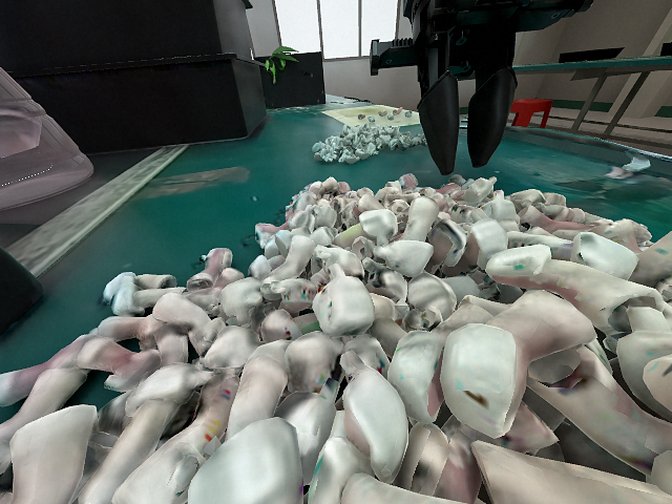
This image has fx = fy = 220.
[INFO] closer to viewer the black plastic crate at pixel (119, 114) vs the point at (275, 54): the black plastic crate at pixel (119, 114)
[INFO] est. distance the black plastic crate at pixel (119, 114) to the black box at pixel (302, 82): 48.8cm
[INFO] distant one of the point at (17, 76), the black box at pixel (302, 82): the black box at pixel (302, 82)
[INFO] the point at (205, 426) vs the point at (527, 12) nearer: the point at (205, 426)
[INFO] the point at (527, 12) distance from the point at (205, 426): 21.6cm
